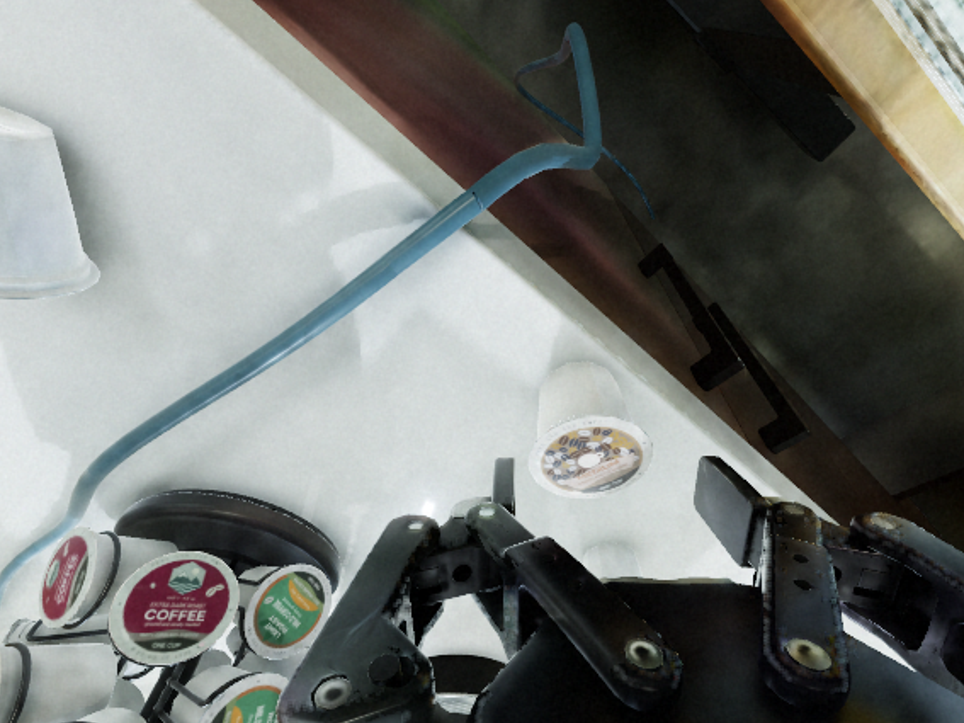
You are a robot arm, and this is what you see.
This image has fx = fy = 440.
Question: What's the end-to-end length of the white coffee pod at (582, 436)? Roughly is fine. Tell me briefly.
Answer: Estimated 6cm.

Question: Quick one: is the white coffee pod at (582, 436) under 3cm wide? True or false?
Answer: false

